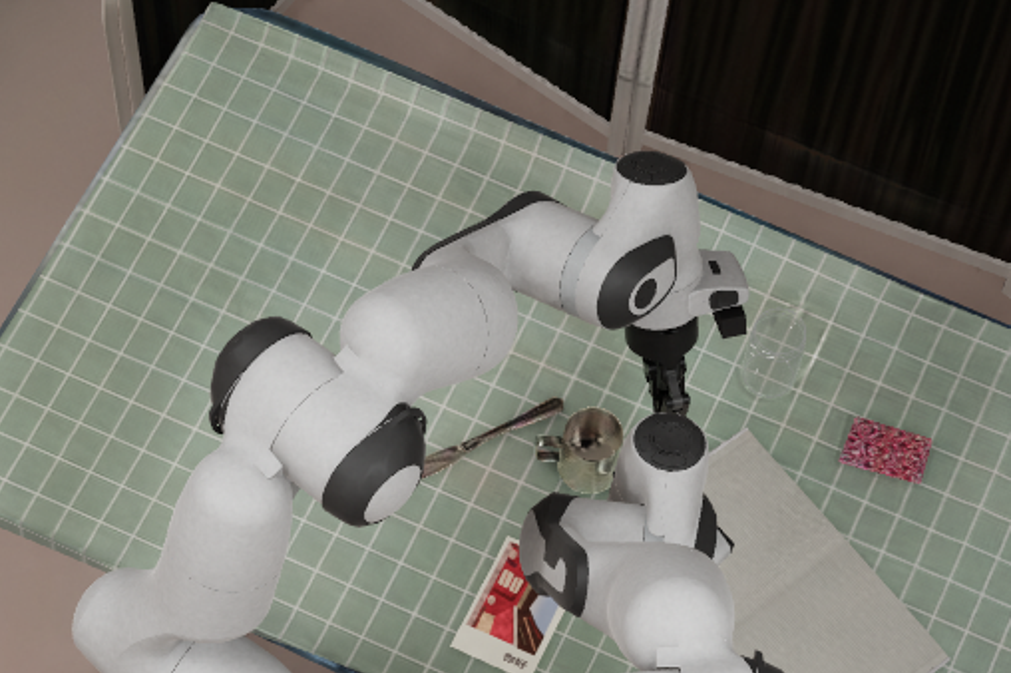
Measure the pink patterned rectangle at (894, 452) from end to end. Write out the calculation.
Actual size ≈ 9.0 cm
Opposite edges: (847, 439), (927, 461)
Size in pixels = √((927 − 847)² + (461 − 439)²) = 83 px
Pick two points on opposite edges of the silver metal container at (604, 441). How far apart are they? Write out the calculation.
Actual size ≈ 8.6 cm
Opposite edges: (567, 421), (606, 487)
Size in pixels = √((606 − 567)² + (487 − 421)²) = 77 px
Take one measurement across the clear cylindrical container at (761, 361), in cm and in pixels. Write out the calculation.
Actual size ≈ 6.1 cm
Opposite edges: (746, 346), (801, 359)
Size in pixels = √((801 − 746)² + (359 − 346)²) = 57 px
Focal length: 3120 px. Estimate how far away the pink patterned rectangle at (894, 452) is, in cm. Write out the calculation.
Distance from the camera = focal length × actual size / size in pixels = 3120 × 9.0 / 83 = 338.3 cm
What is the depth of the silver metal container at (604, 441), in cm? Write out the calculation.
Distance from the camera = focal length × actual size / size in pixels = 3120 × 8.6 / 77 = 348.5 cm
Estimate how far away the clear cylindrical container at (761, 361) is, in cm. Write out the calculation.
Distance from the camera = focal length × actual size / size in pixels = 3120 × 6.1 / 57 = 333.9 cm
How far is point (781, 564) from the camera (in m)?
3.402
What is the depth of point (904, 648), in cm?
336.5
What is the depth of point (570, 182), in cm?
358.9
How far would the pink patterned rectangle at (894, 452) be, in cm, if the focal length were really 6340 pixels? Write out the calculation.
Distance from the camera = focal length × actual size / size in pixels = 6340 × 9.0 / 83 = 687.5 cm
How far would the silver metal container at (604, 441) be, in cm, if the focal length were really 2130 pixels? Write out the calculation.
Distance from the camera = focal length × actual size / size in pixels = 2130 × 8.6 / 77 = 237.9 cm
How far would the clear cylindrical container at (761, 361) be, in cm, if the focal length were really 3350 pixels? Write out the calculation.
Distance from the camera = focal length × actual size / size in pixels = 3350 × 6.1 / 57 = 358.5 cm
